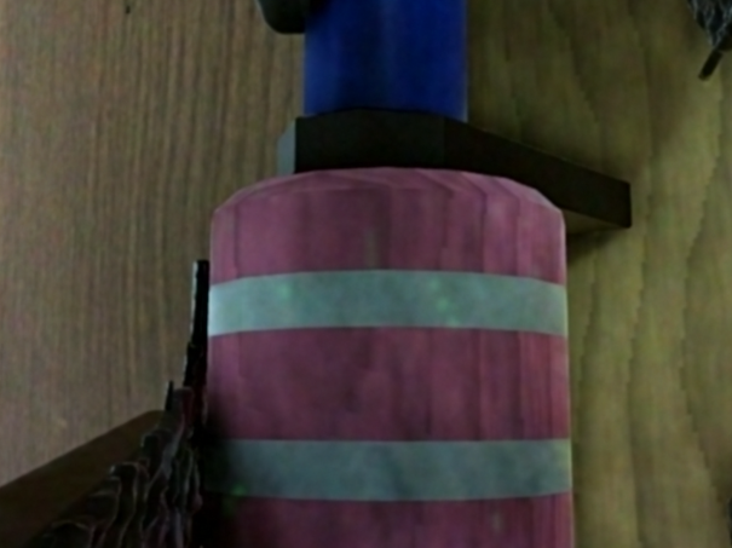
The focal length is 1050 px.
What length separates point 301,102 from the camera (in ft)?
0.88

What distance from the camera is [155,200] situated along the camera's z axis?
0.942ft

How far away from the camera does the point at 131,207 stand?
0.955 feet

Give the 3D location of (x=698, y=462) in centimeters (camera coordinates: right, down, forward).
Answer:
(3.2, 1.8, 10.2)

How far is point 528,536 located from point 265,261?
2.8 cm

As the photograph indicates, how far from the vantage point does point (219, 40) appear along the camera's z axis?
0.28m

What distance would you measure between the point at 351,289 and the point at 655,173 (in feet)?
0.15

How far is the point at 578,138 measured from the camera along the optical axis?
0.368 feet

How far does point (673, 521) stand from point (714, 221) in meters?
0.03

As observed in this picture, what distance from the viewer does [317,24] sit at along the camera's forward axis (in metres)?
0.09

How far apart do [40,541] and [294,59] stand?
0.759 feet

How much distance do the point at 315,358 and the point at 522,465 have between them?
1.7 centimetres

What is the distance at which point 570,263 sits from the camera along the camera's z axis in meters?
0.11

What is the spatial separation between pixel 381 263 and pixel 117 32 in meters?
0.25

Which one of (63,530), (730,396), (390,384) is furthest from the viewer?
(730,396)

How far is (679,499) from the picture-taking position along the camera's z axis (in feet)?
0.34

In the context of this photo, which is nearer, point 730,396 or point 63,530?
point 63,530

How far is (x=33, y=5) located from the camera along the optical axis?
0.32 m

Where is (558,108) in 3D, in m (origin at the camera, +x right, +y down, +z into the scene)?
(0.021, -0.018, 0.114)

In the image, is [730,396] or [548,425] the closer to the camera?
[548,425]

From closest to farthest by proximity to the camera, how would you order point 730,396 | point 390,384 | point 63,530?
point 63,530 → point 390,384 → point 730,396

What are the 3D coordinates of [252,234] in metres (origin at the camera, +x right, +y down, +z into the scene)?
(-0.009, -0.003, 0.079)
